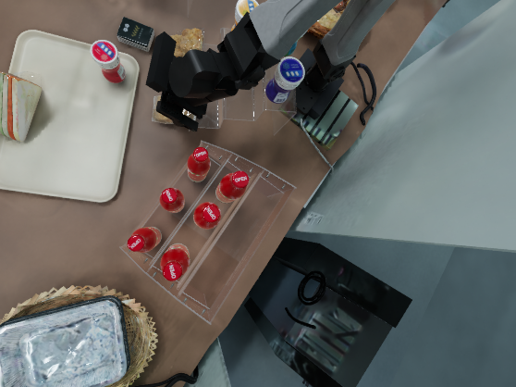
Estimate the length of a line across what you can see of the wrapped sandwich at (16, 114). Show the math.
Actual size ≈ 15.8 cm
Edges: (15, 140), (18, 72)
Apparent size = √((18 − 15)² + (140 − 72)²) = 68 px
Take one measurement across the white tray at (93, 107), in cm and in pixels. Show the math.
Actual size ≈ 38.1 cm
Edges: (47, 195), (85, 42)
Apparent size = √((85 − 47)² + (195 − 42)²) = 158 px
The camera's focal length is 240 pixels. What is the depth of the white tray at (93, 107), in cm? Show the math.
Depth = focal length × actual size ÷ apparent size = 240 × 38.1 ÷ 158 = 57.9 cm
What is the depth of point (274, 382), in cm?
136.7
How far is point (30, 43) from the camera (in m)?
0.57
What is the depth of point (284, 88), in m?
0.47
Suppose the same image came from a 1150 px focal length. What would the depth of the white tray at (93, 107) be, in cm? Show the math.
Depth = focal length × actual size ÷ apparent size = 1150 × 38.1 ÷ 158 = 277.3 cm
